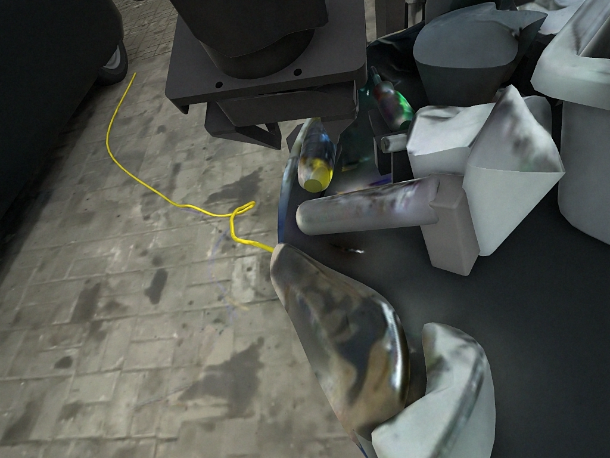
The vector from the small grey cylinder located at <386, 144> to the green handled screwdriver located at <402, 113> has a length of 6.0 cm.
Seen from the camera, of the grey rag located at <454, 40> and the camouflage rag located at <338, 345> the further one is the grey rag.
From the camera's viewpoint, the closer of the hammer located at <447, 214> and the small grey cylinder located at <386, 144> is the hammer.
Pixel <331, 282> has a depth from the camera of 19.9 cm.
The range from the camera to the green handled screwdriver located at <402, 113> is 26.1 cm.
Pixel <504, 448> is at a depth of 15.6 cm.
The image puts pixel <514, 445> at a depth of 15.5 cm.
